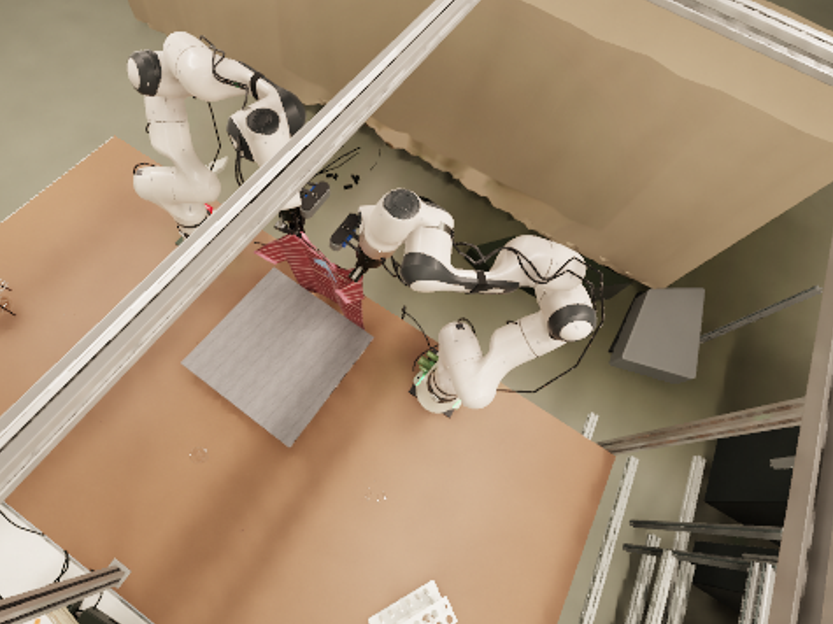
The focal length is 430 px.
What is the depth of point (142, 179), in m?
1.307
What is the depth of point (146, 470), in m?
1.342
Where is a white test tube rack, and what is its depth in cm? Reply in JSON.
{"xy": [409, 609], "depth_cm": 126.4}
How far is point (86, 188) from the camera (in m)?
1.732
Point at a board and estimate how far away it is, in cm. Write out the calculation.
Pixel: (277, 346)
Opposite edges: (235, 405), (318, 298)
Apparent size = sqrt((318 - 235)^2 + (405 - 298)^2) = 135 px
Actual size: about 46.1 cm
Distance = focal length * actual size / apparent size = 430 * 46.1 / 135 = 146.8 cm
